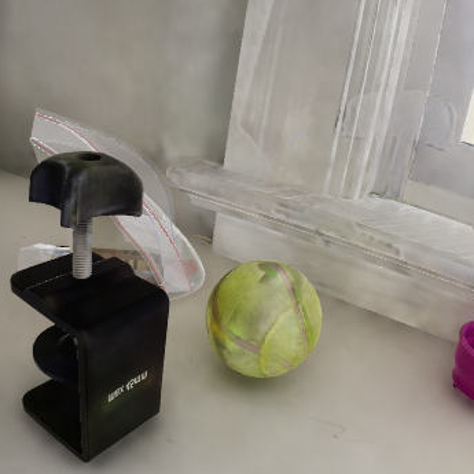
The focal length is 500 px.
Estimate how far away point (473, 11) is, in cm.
30.4
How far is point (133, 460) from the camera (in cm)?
20.7
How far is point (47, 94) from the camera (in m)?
0.465
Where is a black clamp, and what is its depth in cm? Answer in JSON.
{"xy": [99, 379], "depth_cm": 18.3}
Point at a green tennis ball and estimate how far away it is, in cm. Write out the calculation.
Location: (241, 318)
Edge pixels: (263, 259), (263, 377)
Apparent size = 377 - 259 = 118 px
Actual size ≈ 6.1 cm
Depth = focal length × actual size / apparent size = 500 × 6.1 / 118 = 25.8 cm
